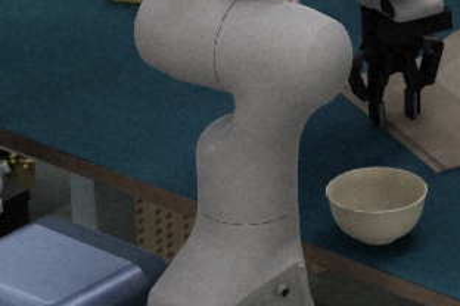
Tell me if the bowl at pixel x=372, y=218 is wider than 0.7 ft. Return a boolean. False
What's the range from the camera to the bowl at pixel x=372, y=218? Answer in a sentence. The scene depth at the bowl at pixel x=372, y=218 is 13.2 ft.
